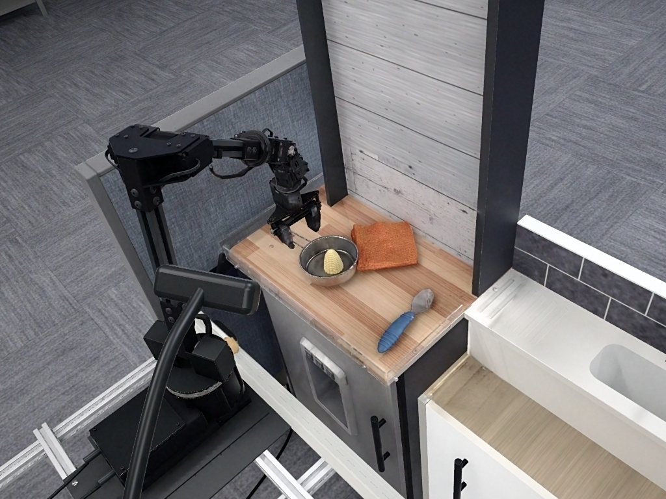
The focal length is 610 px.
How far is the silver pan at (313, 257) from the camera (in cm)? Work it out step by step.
Physical size ≈ 9.5 cm
Opposite edges: (299, 257), (356, 263)
Size in pixels = √((356 - 299)² + (263 - 257)²) = 57 px
Depth = focal length · physical size / size in pixels = 610 · 9.5 / 57 = 101.7 cm
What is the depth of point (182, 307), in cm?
71.1
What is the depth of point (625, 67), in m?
2.417
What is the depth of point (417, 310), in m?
0.910
